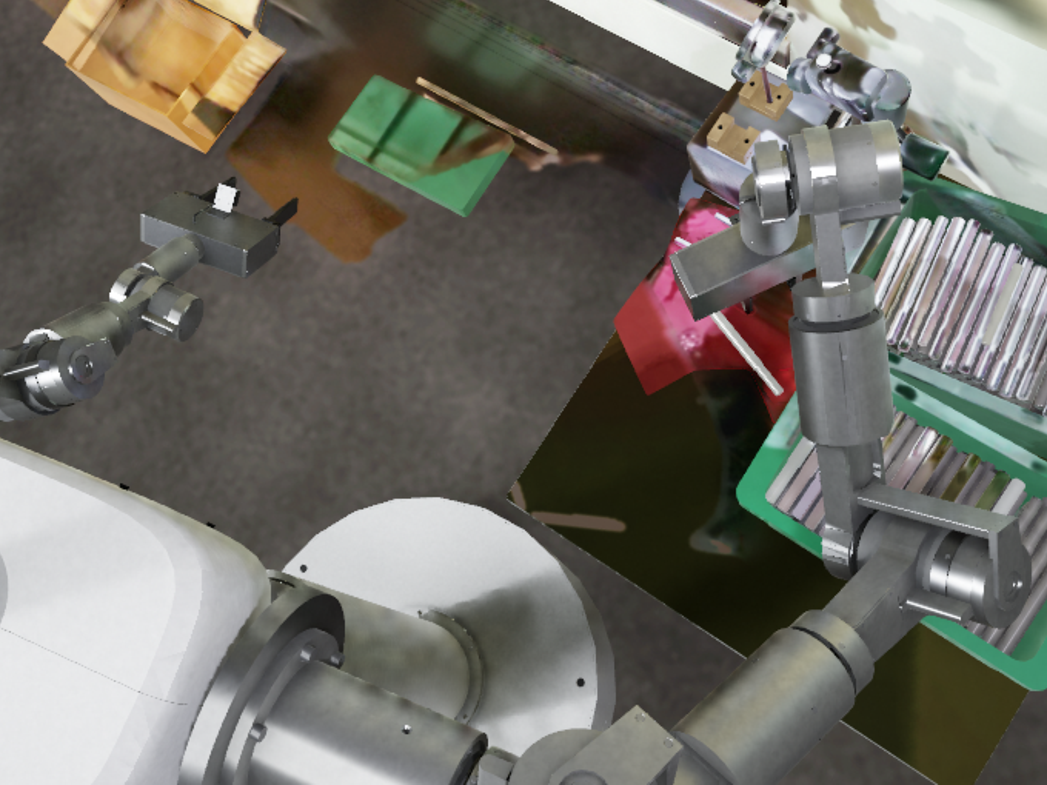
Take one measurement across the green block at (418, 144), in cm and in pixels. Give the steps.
Real size ≈ 14.5 cm
Opposite edges: (399, 182), (440, 104)
Apparent size = √((440 - 399)² + (182 - 104)²) = 88 px
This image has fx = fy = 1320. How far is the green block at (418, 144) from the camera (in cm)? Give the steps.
Distance = focal length · real size / apparent size = 1320 · 14.5 / 88 = 217.5 cm
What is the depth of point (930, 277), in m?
1.243
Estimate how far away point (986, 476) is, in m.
1.207
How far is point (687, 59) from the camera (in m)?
1.560
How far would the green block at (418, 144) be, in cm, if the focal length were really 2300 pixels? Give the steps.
Distance = focal length · real size / apparent size = 2300 · 14.5 / 88 = 379.0 cm
